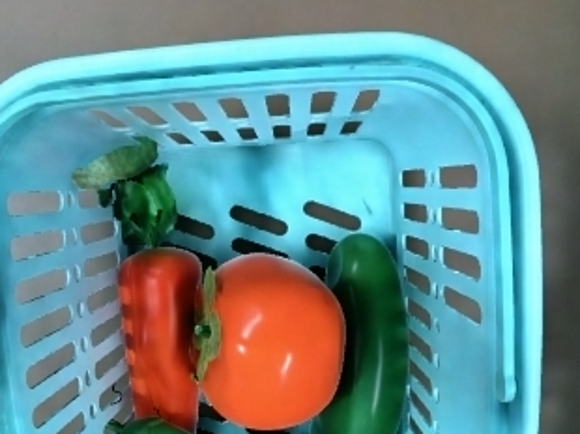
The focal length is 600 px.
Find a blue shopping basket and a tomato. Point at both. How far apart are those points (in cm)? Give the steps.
Blue shopping basket: at (29, 131), depth ≈ 19.7 cm
Tomato: at (285, 369), depth ≈ 24.4 cm
Gap across the image ≈ 13.0 cm
Depth gap = 24.4 − 19.7 = 4.7 cm
Straight-line distance = √(gap across the image² + depth gap²) = √(13.0² + 4.7²) = 13.8 cm
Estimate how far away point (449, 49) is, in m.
0.176
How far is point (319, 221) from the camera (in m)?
0.331
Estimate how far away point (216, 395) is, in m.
0.258
